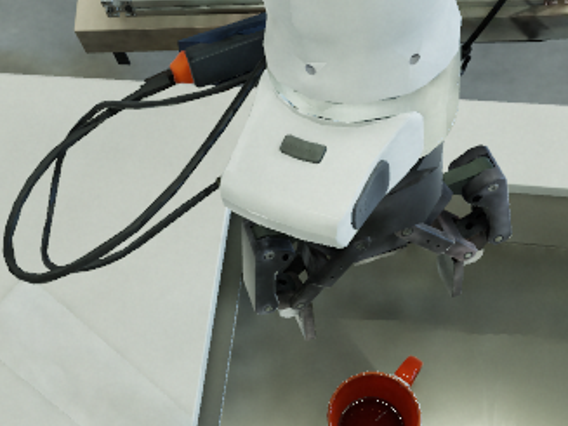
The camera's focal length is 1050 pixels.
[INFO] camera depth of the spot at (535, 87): 200.2 cm
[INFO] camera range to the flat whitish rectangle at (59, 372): 99.2 cm
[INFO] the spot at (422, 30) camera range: 45.0 cm
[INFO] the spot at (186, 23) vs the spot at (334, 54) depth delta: 80.0 cm
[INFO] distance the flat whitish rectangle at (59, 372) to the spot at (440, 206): 52.8 cm
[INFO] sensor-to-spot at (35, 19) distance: 215.8 cm
